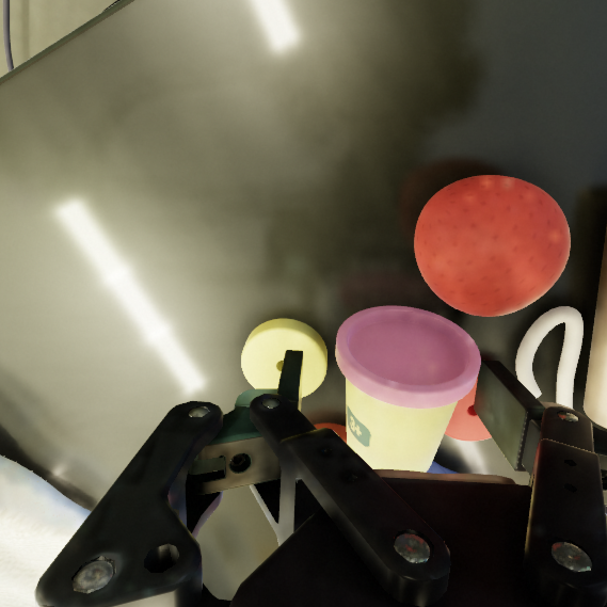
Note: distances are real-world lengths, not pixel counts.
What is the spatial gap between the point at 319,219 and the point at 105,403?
14.2cm

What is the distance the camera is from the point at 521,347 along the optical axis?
0.176 meters

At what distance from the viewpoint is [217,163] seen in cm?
15.9

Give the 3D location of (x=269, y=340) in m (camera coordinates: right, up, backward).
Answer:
(-0.014, -0.015, -0.178)

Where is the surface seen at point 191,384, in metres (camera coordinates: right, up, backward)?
(-0.053, -0.038, -0.206)

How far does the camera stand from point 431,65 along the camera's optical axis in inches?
5.45

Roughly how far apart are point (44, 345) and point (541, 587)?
20.9 centimetres

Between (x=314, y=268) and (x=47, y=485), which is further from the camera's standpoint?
(x=47, y=485)

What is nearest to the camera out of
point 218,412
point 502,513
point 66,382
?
point 502,513

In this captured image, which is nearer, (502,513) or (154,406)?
(502,513)

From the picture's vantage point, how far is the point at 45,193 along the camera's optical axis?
0.557 ft

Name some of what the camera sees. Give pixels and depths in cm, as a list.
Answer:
- red toy fruit (515, 257): 11.9 cm

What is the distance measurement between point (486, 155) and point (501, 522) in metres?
0.119

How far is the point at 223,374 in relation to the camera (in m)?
0.202

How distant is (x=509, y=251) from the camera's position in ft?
0.391

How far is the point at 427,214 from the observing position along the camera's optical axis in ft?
0.433

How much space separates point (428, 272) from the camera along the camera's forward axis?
137mm

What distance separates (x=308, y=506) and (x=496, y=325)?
0.119 meters
